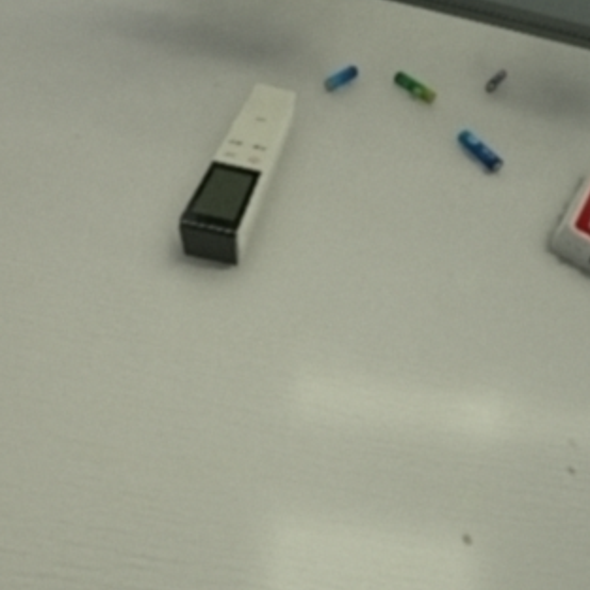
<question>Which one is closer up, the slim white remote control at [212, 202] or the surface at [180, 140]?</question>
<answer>the slim white remote control at [212, 202]</answer>
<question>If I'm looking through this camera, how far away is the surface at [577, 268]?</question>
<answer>about 22.0 cm</answer>
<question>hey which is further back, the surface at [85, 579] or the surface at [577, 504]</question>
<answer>the surface at [577, 504]</answer>
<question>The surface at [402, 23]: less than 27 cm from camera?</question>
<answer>no</answer>
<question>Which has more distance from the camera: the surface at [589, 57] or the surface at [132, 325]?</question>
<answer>the surface at [589, 57]</answer>
